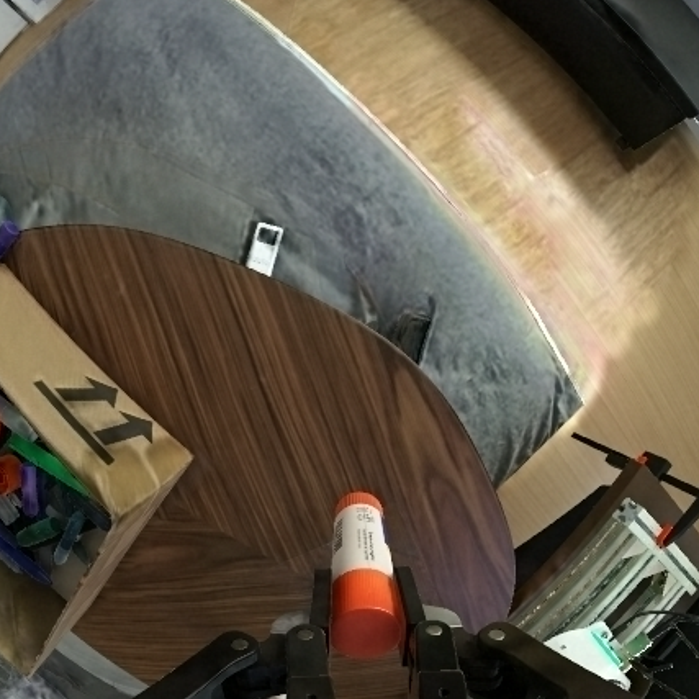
Quick one: depth of the violet pen located at (27, 483)?
22.3 centimetres
Quick one: depth of the point at (667, 563)?
48.5 centimetres
Quick one: depth of the glue stick located at (351, 545)?
16.7 centimetres
